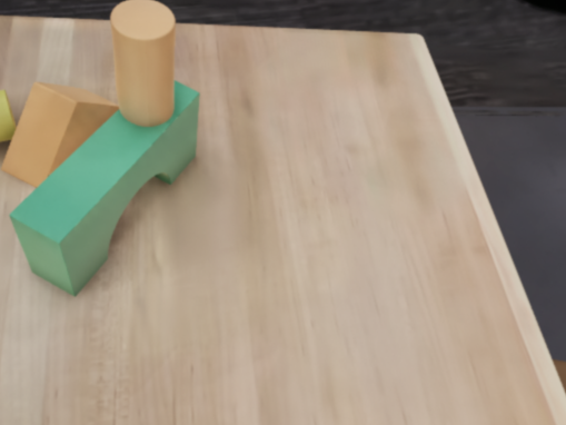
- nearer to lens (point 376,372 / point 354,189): Point 376,372.
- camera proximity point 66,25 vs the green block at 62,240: The green block at 62,240.
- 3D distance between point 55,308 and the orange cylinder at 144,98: 0.154 m.
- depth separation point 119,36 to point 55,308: 0.058 m.
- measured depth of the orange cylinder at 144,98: 0.384 m.
